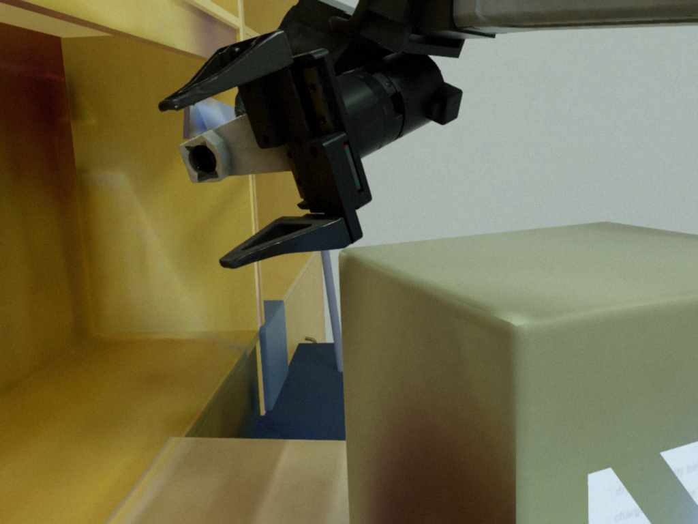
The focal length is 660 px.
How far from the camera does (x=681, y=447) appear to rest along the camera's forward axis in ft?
0.79

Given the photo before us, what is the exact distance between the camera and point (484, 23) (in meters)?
0.41

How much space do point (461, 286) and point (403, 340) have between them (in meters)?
0.04

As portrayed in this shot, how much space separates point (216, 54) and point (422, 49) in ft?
0.45

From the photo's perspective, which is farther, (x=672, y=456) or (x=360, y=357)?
(x=360, y=357)

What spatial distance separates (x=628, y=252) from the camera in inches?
12.59

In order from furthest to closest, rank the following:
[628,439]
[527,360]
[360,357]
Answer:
[360,357] → [628,439] → [527,360]

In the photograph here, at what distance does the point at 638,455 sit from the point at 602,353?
0.143 ft

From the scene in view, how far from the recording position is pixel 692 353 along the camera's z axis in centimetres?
23.7

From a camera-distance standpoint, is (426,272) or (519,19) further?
(519,19)

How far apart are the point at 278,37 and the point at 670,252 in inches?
9.25

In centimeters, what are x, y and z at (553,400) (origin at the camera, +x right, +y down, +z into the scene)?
(6.7, 4.6, 21.8)

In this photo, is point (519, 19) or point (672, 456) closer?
point (672, 456)

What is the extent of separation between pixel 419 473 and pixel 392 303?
7.6 cm

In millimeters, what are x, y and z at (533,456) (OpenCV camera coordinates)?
(61, 64, 219)

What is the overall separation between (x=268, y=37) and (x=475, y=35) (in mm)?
155

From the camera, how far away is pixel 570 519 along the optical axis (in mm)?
229

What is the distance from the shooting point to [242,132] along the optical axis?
0.47 metres

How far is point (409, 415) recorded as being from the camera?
0.975 feet

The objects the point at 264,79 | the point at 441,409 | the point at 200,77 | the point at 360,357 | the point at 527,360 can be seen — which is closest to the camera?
the point at 527,360

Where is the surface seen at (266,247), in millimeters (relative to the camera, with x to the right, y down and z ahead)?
(-49, -9, 395)

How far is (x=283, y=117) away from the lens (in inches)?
16.69

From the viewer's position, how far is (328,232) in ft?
1.34
